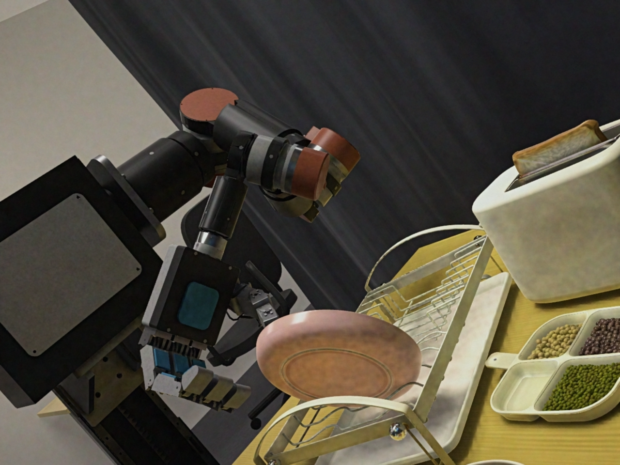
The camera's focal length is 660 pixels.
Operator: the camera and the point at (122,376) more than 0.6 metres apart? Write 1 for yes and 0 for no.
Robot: 1
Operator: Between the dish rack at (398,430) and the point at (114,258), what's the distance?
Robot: 0.615 metres
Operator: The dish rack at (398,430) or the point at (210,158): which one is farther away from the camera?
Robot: the point at (210,158)
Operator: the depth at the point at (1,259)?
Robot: 1.012 metres
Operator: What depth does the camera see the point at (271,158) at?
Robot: 0.887 metres
